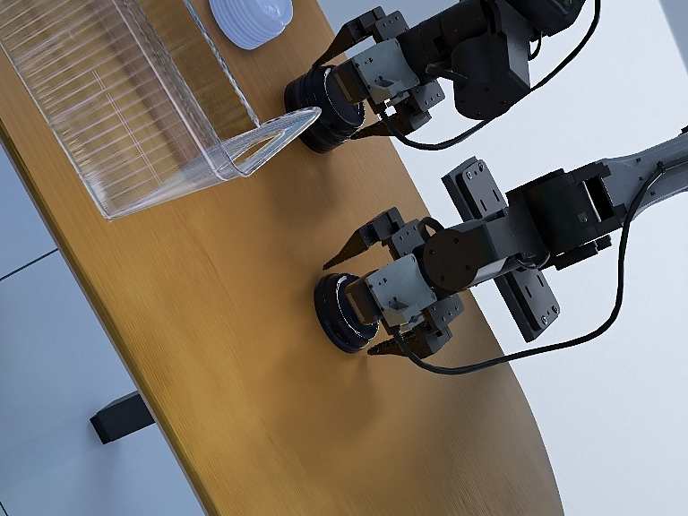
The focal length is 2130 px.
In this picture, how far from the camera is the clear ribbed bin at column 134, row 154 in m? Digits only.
1.80
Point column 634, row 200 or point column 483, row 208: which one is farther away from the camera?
point column 483, row 208
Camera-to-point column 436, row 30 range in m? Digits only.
2.09
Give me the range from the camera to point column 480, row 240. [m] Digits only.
1.91
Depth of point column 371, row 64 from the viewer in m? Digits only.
2.07
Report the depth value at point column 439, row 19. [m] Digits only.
2.10
